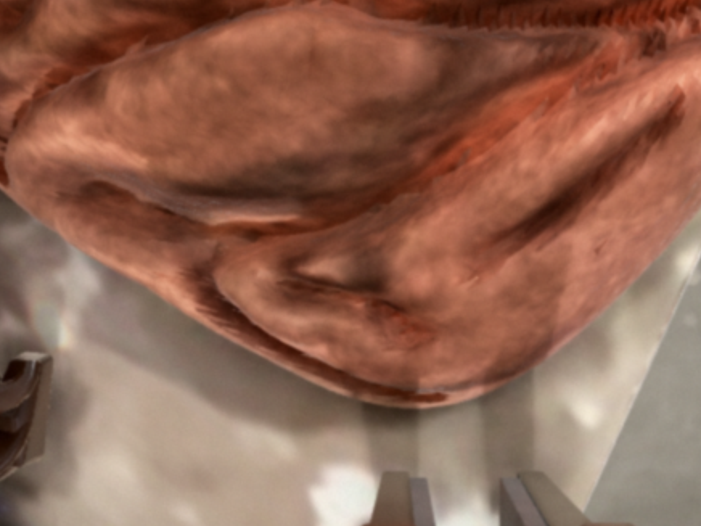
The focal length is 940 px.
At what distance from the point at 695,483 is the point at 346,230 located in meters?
0.908

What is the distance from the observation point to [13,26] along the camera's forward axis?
0.484 ft

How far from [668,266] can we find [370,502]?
0.217ft

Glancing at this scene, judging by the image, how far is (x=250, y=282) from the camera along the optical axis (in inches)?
5.48

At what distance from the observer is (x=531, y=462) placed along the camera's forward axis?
16.2cm

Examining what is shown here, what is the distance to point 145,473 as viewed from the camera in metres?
0.174

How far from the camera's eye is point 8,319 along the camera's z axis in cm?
17.7

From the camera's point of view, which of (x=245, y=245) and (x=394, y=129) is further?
(x=245, y=245)

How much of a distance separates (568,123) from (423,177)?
0.023 metres

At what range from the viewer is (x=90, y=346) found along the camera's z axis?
0.175 m

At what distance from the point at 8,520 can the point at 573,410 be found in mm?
106

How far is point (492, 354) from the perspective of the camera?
14.0 centimetres

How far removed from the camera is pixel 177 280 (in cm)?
14.7

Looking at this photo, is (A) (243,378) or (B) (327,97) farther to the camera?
(A) (243,378)

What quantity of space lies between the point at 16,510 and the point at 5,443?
1.10 inches

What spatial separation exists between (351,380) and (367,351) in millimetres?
17

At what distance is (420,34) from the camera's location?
123 millimetres

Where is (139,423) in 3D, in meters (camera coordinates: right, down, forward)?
(-0.039, 0.029, 0.174)

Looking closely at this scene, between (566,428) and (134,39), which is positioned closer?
(134,39)

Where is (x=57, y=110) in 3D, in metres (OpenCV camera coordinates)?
(-0.041, -0.022, 0.134)

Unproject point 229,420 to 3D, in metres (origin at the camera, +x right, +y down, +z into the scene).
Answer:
(-0.022, 0.029, 0.171)
